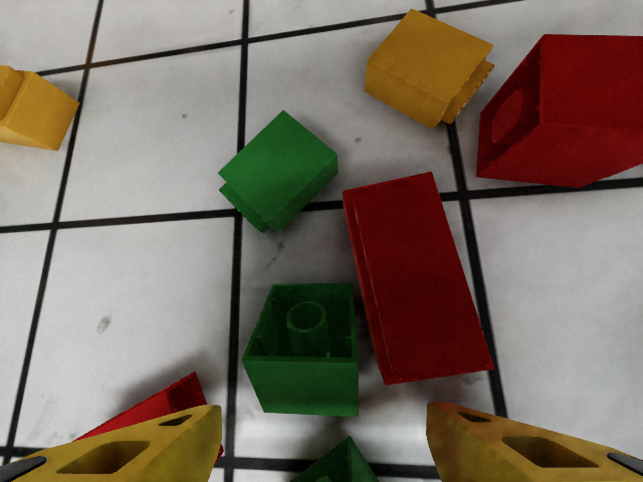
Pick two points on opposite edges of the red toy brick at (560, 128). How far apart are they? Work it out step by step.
Real size ≈ 4.9 cm
Edges: (559, 185), (562, 34)
Apparent size = √((562 - 559)² + (185 - 34)²) = 151 px
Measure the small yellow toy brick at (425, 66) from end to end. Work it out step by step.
Real size ≈ 4.3 cm
Edges: (382, 42), (474, 93)
Apparent size = √((474 - 382)² + (93 - 42)²) = 105 px
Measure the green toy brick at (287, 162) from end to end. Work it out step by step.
Real size ≈ 4.3 cm
Edges: (239, 211), (315, 135)
Apparent size = √((315 - 239)² + (211 - 135)²) = 107 px
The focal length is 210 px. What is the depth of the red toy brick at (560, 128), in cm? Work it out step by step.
Distance from the camera = focal length · real size / apparent size = 210 · 4.9 / 151 = 6.8 cm
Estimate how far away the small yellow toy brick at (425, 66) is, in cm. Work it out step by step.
Distance from the camera = focal length · real size / apparent size = 210 · 4.3 / 105 = 8.6 cm
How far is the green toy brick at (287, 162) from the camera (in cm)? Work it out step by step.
Distance from the camera = focal length · real size / apparent size = 210 · 4.3 / 107 = 8.4 cm
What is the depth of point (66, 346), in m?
0.10
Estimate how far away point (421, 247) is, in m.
0.07
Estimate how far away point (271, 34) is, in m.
0.12
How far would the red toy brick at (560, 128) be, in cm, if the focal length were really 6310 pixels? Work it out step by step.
Distance from the camera = focal length · real size / apparent size = 6310 · 4.9 / 151 = 204.8 cm
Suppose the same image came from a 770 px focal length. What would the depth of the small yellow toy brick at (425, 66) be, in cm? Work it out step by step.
Distance from the camera = focal length · real size / apparent size = 770 · 4.3 / 105 = 31.5 cm
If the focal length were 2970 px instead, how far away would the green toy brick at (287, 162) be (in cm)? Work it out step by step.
Distance from the camera = focal length · real size / apparent size = 2970 · 4.3 / 107 = 119.4 cm
